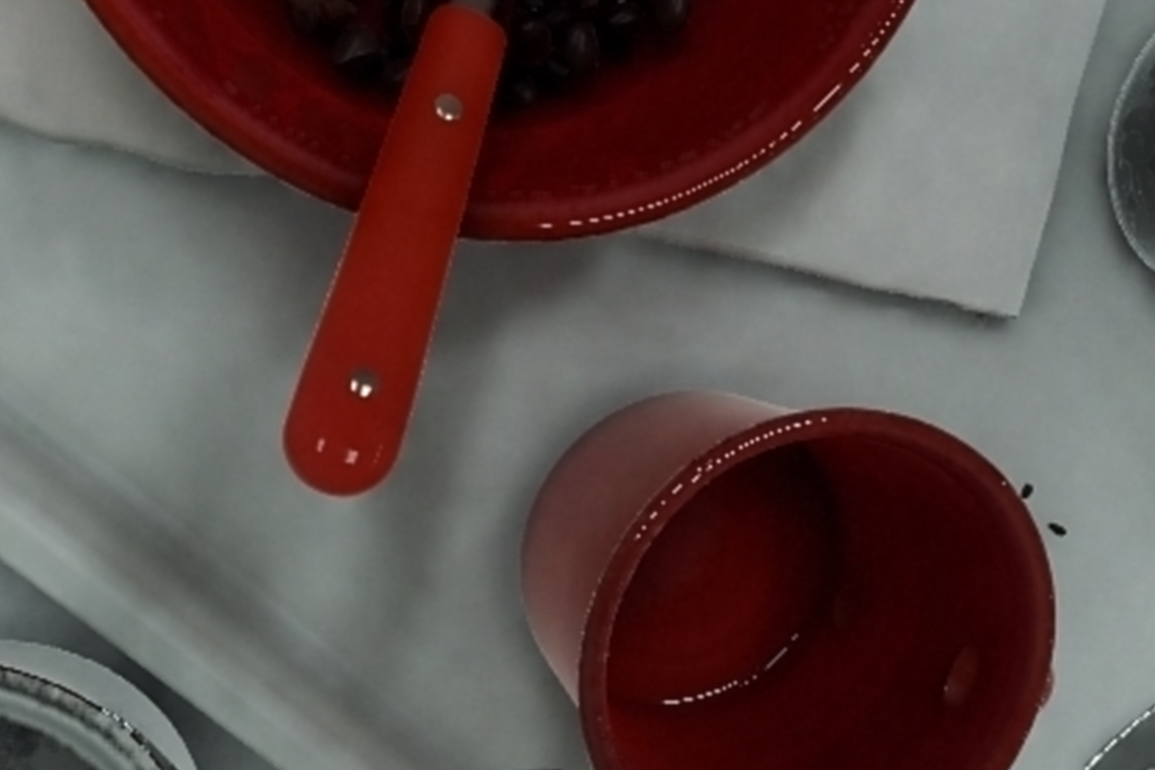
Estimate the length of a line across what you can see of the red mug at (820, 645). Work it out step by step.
Real size ≈ 9.7 cm
Edges: (540, 645), (1055, 645)
Size in the image = 1055 − 540 = 515 px
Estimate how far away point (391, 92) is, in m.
0.254
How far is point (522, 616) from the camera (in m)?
0.303
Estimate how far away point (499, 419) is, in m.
0.291
